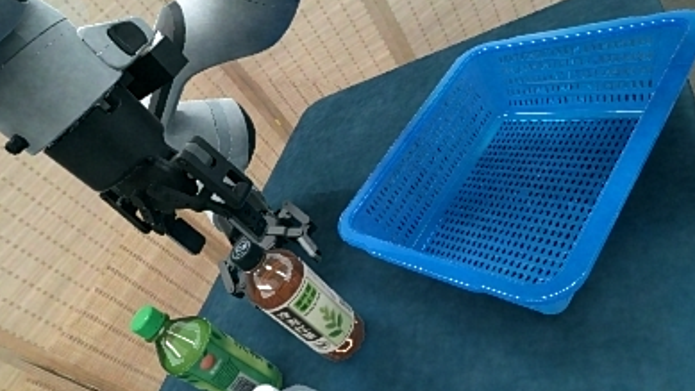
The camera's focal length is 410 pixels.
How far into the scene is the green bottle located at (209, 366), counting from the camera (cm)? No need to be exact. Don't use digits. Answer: forty-two centimetres
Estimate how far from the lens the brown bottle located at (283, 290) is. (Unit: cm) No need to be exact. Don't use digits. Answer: thirty-nine centimetres
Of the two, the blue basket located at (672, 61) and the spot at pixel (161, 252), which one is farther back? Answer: the spot at pixel (161, 252)
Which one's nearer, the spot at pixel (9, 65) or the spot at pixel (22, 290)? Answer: the spot at pixel (9, 65)
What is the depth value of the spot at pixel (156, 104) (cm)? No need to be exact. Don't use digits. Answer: forty-eight centimetres
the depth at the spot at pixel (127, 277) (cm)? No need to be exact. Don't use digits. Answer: one hundred eleven centimetres
